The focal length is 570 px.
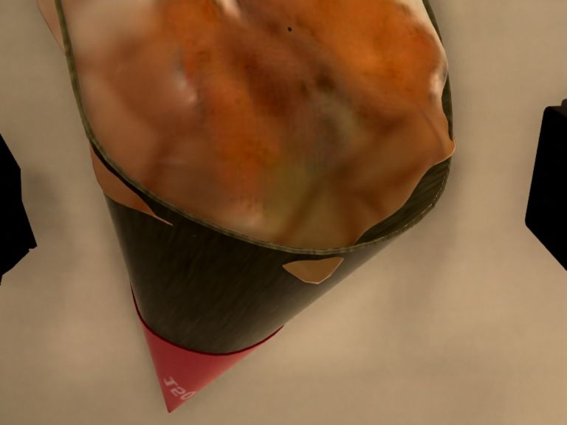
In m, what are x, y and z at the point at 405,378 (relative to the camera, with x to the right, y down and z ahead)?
(0.031, 0.042, 0.144)

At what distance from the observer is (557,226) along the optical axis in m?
0.078

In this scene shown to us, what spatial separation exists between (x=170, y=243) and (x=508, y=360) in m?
0.105

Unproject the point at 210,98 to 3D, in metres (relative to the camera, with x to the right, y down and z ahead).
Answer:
(-0.009, -0.014, 0.067)

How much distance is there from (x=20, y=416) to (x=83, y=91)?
0.115 metres

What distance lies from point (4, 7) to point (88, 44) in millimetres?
52

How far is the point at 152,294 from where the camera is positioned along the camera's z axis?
0.086m

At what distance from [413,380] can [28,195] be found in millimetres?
102

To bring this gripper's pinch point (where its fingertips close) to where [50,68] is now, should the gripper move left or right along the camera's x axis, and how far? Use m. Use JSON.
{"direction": "left", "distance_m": 0.044}

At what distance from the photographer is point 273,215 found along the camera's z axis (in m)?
0.068

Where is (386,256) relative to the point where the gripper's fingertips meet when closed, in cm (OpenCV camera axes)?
(2.4, 1.6, 4.4)

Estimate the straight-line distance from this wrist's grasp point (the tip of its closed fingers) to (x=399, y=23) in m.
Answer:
0.031

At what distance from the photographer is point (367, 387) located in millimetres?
144

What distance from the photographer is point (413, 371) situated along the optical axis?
0.468 feet

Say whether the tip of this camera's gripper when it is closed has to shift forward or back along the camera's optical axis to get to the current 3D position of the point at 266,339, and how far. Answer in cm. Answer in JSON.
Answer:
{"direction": "forward", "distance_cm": 2.5}

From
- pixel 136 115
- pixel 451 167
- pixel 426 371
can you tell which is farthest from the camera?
pixel 426 371

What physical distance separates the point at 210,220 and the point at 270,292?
1.8 cm

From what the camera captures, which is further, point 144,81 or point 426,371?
point 426,371

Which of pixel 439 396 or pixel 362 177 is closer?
pixel 362 177

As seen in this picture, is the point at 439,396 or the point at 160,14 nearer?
the point at 160,14

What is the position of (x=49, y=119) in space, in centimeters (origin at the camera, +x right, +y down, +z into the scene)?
(-4.7, -1.9, 11.3)

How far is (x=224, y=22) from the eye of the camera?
7.2cm

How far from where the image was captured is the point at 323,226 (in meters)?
0.072

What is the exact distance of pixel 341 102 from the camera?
77 millimetres

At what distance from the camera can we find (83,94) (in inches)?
2.55

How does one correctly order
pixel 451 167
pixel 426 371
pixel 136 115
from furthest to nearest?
pixel 426 371
pixel 451 167
pixel 136 115

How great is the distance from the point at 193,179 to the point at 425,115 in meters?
0.041
